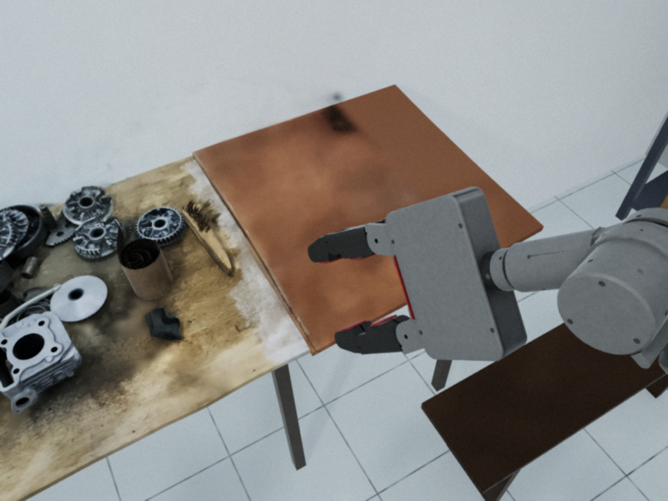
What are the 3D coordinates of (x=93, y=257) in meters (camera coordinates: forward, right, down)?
(1.162, -0.501, 0.014)

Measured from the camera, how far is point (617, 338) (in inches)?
14.93

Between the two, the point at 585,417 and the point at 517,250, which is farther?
the point at 585,417

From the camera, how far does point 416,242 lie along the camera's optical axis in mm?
610

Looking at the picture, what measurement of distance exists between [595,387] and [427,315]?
42.21 inches

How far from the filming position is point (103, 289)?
1.097m

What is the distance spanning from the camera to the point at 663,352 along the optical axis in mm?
422

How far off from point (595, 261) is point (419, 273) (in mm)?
250

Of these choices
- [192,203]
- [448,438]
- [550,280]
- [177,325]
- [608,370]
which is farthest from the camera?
[608,370]

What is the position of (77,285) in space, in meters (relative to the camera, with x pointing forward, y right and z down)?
(1.095, -0.503, 0.069)

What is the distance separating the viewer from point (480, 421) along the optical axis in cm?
142.6

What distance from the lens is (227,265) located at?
112.9 cm

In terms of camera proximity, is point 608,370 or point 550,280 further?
point 608,370

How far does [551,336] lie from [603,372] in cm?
15.9

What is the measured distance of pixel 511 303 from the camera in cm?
57.2

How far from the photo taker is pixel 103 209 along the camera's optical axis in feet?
4.122

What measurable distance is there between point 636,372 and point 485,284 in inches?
47.12
